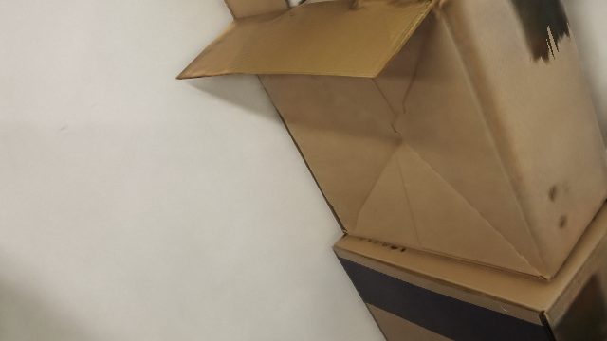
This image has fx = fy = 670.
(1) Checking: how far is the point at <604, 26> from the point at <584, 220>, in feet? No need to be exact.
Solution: 1 ft
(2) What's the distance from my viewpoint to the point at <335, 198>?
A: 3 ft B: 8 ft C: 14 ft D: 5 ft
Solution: D
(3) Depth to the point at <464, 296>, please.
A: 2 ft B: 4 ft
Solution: B
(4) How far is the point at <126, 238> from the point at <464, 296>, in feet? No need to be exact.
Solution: 2 ft
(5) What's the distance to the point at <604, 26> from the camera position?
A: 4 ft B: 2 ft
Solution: A
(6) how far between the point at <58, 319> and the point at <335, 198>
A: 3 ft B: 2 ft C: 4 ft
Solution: B
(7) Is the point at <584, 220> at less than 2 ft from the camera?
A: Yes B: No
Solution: B
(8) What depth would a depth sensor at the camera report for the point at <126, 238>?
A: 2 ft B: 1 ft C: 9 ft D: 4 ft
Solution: D
